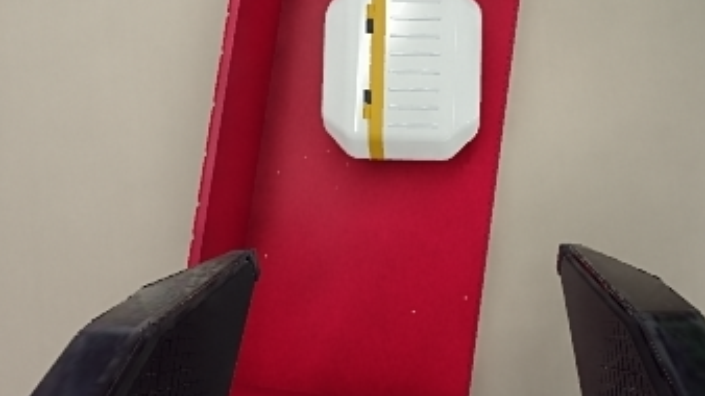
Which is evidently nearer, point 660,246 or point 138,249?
point 660,246

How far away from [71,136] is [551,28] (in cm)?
15.1

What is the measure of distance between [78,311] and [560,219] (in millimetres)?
148

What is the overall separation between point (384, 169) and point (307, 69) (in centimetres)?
3.9

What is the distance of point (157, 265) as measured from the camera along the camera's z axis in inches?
6.64

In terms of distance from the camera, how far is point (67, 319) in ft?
0.57

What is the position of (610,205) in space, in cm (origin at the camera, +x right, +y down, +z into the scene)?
(8.0, 0.2, 14.6)

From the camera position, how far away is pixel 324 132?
156mm

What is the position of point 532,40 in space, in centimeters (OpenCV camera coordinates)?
(5.7, -4.9, 14.6)

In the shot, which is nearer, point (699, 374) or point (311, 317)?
point (699, 374)

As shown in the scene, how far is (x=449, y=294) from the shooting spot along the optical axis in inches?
6.04

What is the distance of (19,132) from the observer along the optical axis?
0.17 metres

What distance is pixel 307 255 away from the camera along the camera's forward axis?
0.16 meters

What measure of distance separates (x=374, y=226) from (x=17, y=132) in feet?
0.37

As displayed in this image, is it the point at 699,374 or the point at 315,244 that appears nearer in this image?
the point at 699,374

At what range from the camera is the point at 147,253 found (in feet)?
0.55

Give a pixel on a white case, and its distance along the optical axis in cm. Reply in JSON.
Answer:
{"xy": [374, 92], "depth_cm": 13.2}

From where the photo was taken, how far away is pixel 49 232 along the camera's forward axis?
173 millimetres
